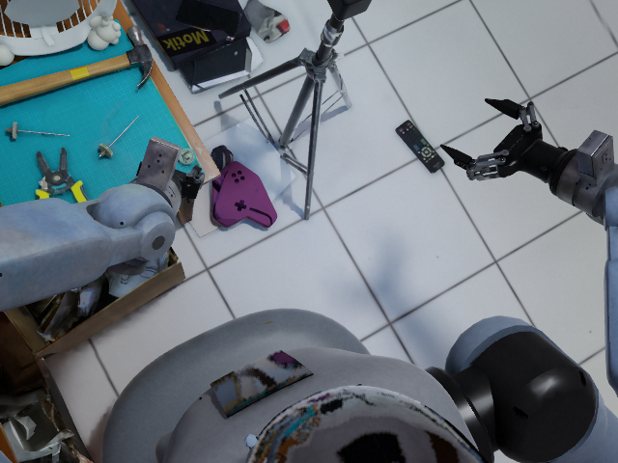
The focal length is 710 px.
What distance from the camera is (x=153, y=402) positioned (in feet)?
4.153

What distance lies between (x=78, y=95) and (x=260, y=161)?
544 millimetres

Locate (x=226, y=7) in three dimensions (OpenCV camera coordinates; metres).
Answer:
(-0.189, -0.515, 1.637)

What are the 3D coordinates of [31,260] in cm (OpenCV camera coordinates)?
(-27.5, 2.9, 70.7)

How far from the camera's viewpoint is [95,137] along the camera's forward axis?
1164mm

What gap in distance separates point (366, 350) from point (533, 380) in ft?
2.622

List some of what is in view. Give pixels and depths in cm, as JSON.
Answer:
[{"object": "black tripod", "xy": [334, 25], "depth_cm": 105.2}, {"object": "yellow wire stripper", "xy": [48, 183], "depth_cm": 113.2}, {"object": "flat black box", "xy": [202, 42], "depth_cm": 160.8}]

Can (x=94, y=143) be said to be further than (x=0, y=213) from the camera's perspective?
Yes

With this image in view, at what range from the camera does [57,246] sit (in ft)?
2.387

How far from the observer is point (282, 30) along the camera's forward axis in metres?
1.701

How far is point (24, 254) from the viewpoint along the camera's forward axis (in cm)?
70.0

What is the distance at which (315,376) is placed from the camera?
58.2 centimetres

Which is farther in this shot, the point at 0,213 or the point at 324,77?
the point at 324,77

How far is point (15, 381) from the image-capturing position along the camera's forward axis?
4.503ft

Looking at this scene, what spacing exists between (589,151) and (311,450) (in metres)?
0.692

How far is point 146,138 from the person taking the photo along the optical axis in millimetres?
1178

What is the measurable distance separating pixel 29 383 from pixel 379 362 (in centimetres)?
101.2

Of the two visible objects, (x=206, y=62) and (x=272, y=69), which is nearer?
(x=272, y=69)
